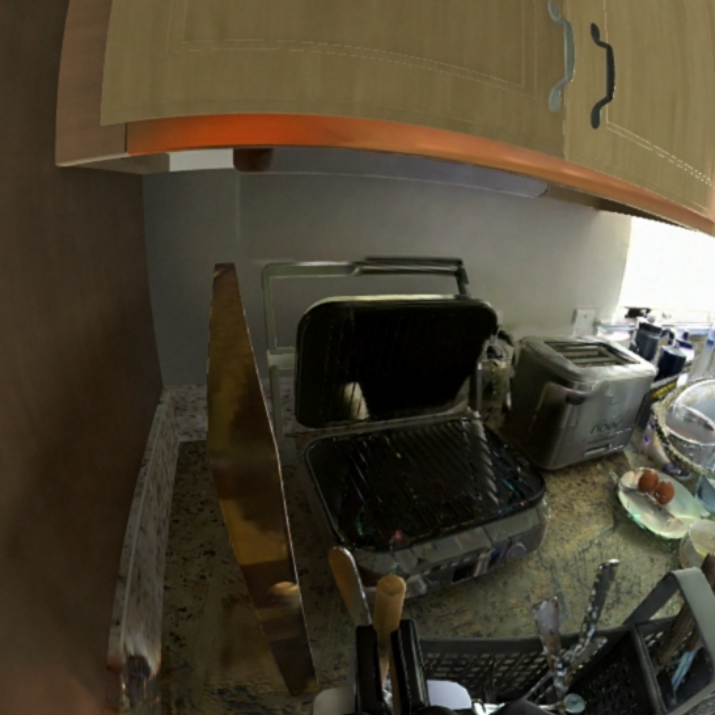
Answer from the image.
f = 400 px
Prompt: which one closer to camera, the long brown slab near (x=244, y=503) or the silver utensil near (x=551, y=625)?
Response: The long brown slab sits closer.

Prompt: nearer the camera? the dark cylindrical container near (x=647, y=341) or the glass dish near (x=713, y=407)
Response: It's the glass dish.

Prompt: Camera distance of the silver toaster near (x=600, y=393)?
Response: Roughly 576 mm.

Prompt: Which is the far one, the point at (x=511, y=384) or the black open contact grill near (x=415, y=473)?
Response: I'd go with the point at (x=511, y=384).

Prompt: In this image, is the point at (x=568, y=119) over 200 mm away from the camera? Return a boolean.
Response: True

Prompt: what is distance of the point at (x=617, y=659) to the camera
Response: Roughly 224 mm from the viewpoint.

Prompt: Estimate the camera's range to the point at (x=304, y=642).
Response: It's roughly 235 mm from the lens.

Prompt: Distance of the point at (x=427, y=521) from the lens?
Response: The depth is 419 mm.

